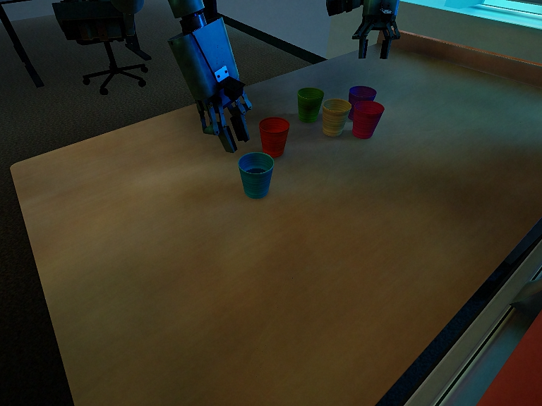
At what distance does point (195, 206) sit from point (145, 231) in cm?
11.8

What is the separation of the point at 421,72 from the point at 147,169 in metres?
1.099

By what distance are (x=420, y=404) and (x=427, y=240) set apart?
0.319 meters

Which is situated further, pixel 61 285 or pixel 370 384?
pixel 61 285

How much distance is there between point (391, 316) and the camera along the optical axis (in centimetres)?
49.9

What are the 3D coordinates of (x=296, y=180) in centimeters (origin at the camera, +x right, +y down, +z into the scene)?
(5.9, -5.3, 73.4)

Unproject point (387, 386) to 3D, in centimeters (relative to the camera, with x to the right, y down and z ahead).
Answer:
(15.8, 25.2, 42.6)

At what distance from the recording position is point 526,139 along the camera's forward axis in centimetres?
88.4

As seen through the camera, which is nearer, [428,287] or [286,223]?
[428,287]

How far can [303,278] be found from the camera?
54.2 cm

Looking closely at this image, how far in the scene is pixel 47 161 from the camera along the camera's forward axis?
30.09 inches

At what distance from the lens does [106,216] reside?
63.1 cm

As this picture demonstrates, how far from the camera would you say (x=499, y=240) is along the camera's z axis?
2.040ft

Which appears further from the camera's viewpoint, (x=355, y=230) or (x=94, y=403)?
(x=355, y=230)

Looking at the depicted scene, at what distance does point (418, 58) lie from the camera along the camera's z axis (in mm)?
1327

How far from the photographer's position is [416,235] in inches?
24.56

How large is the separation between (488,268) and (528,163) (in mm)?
406

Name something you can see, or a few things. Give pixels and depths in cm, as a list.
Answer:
- green plastic cup (309,103): 87.4 cm
- teal-blue plastic cup (250,163): 68.4 cm
- pink plastic cup (366,121): 82.4 cm
- yellow plastic cup (331,120): 83.6 cm
- orange-red plastic cup (274,130): 80.6 cm
